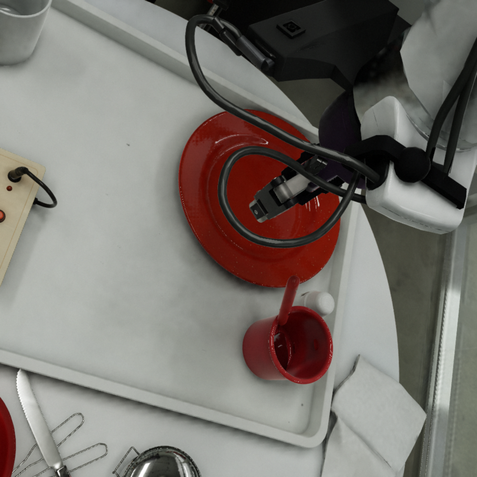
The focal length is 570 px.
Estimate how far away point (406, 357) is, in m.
1.86
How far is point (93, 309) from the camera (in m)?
0.65
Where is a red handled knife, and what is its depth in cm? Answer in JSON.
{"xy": [39, 431], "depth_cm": 59.0}
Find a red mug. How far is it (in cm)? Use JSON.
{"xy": [303, 343], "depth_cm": 74.2}
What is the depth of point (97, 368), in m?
0.64
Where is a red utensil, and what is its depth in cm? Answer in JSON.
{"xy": [279, 346], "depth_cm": 73.9}
